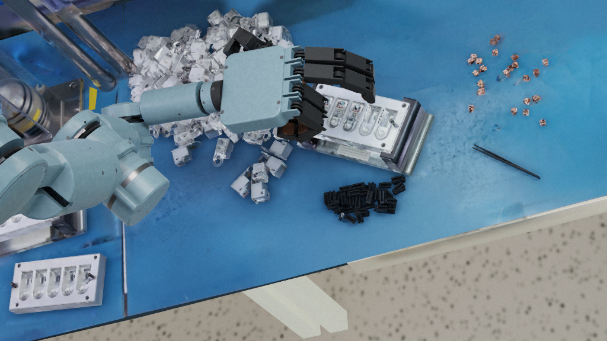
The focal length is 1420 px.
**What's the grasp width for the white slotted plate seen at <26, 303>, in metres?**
0.08 m

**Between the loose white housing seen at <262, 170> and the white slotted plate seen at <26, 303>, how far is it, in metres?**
0.42 m

